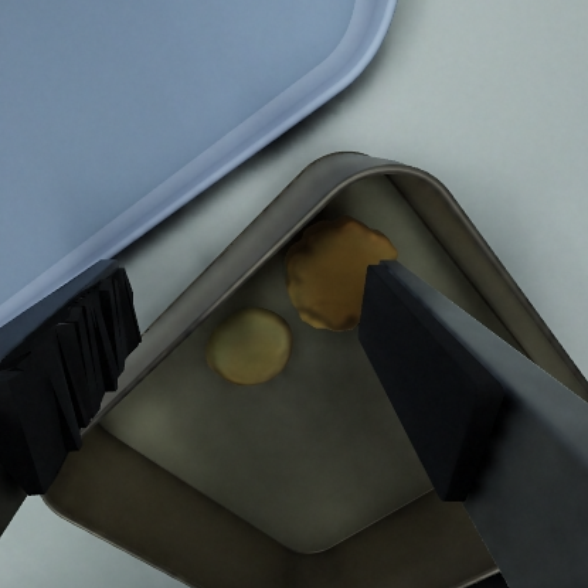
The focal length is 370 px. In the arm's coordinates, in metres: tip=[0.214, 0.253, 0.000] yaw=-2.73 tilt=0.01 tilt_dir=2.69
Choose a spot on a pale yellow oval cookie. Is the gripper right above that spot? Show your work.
Pale yellow oval cookie: at (265, 350)
Spot straight below the gripper: (249, 274)
Error right in the image ≈ 0.006 m
Error up in the image ≈ -0.051 m
Image right, in the arm's axes = (cos(yaw), sin(yaw)) = (cos(-2.73), sin(-2.73)) = (-0.916, -0.400)
Image up, in the arm's axes = (-sin(yaw), cos(yaw)) = (0.400, -0.916)
Move = error right · image right + error up · image up = 0.006 · (-0.916, -0.400) + (-0.051) · (0.400, -0.916) = (-0.026, 0.044) m
Goal = tip + move = (0.214, 0.253) + (-0.026, 0.044) = (0.188, 0.297) m
Length of the move = √((-0.026)² + 0.044²) = 0.051 m
Lined up (within 0.02 m)? 0.051 ≥ 0.02, so no
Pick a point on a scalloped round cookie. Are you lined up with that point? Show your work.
Scalloped round cookie: at (316, 294)
Spot straight below the gripper: (249, 274)
Error right in the image ≈ 0.026 m
Error up in the image ≈ -0.021 m
Image right, in the arm's axes = (cos(yaw), sin(yaw)) = (cos(-2.73), sin(-2.73)) = (-0.916, -0.400)
Image up, in the arm's axes = (-sin(yaw), cos(yaw)) = (0.400, -0.916)
Move = error right · image right + error up · image up = 0.026 · (-0.916, -0.400) + (-0.021) · (0.400, -0.916) = (-0.032, 0.009) m
Goal = tip + move = (0.214, 0.253) + (-0.032, 0.009) = (0.182, 0.262) m
Length of the move = √((-0.032)² + 0.009²) = 0.033 m
Lined up (within 0.02 m)? 0.033 ≥ 0.02, so no
